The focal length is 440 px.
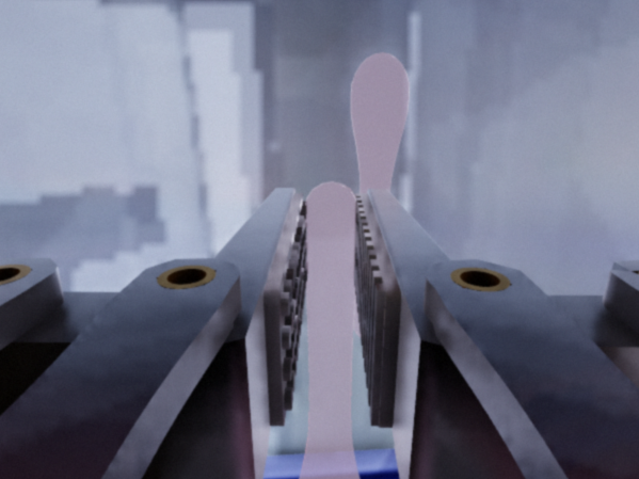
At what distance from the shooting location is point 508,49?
15.1cm

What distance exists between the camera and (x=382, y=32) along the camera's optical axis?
15.9 centimetres

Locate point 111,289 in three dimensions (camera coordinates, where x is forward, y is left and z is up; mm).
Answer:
(174, 81, -20)

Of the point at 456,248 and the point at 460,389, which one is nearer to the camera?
the point at 460,389

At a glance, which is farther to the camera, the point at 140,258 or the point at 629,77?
the point at 140,258

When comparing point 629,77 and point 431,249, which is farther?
point 629,77

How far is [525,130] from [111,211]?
6.05 inches

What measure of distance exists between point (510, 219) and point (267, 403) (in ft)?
0.458

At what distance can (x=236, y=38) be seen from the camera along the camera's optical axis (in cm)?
15.8

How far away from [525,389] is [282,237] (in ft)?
0.168

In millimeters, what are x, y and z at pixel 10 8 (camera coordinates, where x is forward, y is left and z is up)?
(135, 93, 70)

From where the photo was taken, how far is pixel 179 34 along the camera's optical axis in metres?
0.156

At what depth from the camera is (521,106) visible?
0.509ft

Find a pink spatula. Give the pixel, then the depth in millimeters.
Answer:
(378, 92), 165 millimeters

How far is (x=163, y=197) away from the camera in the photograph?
172 mm

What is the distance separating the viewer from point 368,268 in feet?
0.226

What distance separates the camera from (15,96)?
0.142m

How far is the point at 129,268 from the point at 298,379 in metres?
0.093
